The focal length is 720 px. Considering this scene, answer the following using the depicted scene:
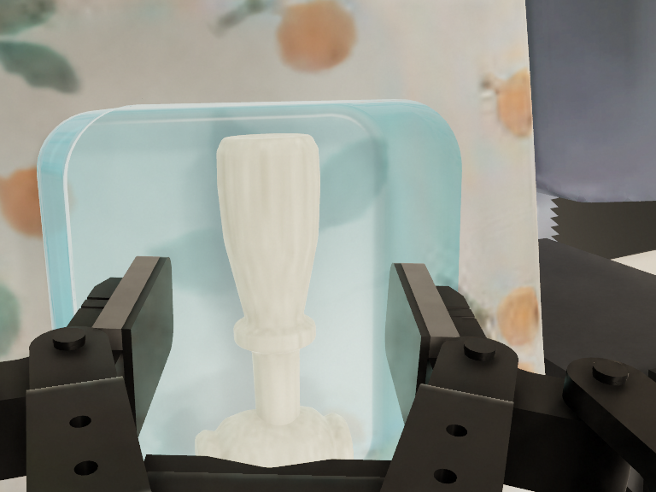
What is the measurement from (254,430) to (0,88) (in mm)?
128

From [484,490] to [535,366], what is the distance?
0.699ft

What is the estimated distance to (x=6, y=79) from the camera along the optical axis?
208 millimetres

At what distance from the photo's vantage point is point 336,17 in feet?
0.759

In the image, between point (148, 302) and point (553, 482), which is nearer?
point (553, 482)

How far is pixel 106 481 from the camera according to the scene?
7.4 cm

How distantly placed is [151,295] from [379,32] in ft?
0.451

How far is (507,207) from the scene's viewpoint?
26.2cm

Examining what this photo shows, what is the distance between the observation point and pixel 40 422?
0.274 ft

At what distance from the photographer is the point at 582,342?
1.214ft

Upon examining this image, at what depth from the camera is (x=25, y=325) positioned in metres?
0.224

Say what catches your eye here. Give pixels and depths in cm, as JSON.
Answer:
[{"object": "beige toy hammer", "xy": [266, 166], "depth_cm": 20.2}]

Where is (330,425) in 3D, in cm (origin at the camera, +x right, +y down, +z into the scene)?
(0.1, 5.9, 23.6)

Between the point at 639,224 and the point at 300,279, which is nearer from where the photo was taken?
the point at 300,279

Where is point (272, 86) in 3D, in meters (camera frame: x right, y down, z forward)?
(-0.018, -0.051, 0.230)

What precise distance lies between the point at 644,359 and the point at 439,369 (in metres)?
0.271

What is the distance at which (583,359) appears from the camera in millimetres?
115
